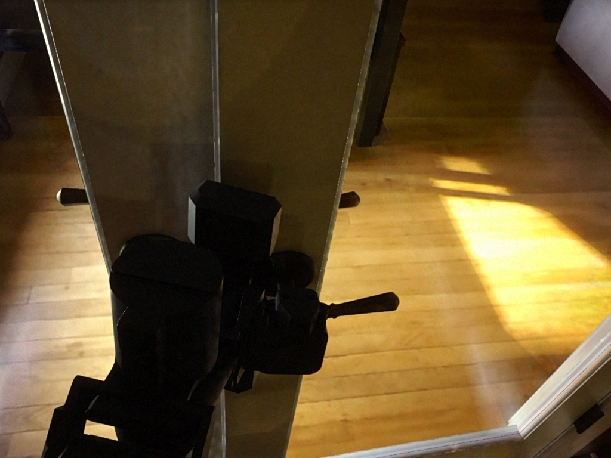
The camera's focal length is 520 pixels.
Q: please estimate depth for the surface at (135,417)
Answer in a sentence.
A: It's roughly 26.5 centimetres from the lens.
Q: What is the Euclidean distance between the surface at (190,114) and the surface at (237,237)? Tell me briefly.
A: Approximately 12.1 centimetres.
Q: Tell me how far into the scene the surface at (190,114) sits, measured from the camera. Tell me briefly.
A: Close to 41.3 centimetres.
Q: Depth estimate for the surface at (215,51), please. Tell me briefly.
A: About 41.4 centimetres from the camera.
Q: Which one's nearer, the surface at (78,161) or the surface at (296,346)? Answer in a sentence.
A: The surface at (296,346) is the nearer one.
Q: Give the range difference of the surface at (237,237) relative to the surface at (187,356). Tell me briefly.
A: 8.3 centimetres farther.
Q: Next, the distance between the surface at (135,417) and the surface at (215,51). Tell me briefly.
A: Looks like 27.9 centimetres.
